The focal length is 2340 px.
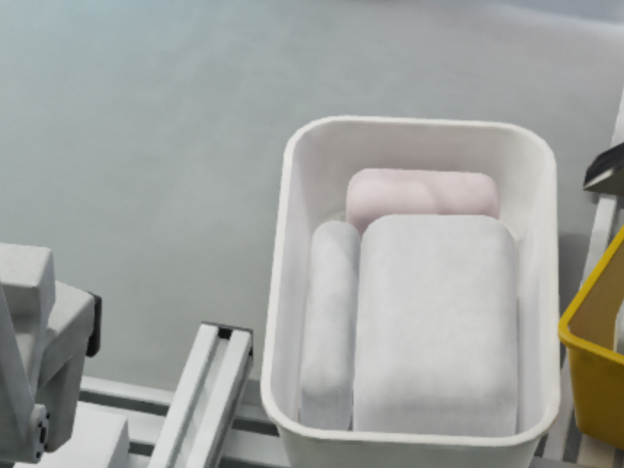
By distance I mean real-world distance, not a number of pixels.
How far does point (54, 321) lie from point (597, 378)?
0.298 meters

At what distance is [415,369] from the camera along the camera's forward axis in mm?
1239

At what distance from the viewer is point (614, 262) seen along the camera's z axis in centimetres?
128.4

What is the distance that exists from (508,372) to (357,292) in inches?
4.58

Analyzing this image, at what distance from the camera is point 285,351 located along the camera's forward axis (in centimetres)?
129.5

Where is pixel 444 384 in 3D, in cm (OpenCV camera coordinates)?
(7.0, 7.9, 123.4)

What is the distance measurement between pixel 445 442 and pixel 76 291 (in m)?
0.207

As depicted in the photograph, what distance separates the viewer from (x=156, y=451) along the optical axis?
125.6 centimetres

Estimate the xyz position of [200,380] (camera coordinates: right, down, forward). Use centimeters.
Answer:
(-6.2, 8.1, 129.3)

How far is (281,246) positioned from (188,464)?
14.1 centimetres

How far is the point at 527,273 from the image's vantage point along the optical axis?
4.508 feet

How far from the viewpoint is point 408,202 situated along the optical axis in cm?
135.6

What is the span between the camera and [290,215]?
4.395ft

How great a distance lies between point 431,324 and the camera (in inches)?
49.71

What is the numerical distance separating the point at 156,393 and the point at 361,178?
174 mm

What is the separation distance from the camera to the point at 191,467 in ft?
4.094

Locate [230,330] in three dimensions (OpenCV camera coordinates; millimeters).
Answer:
(-46, 54, 1320)
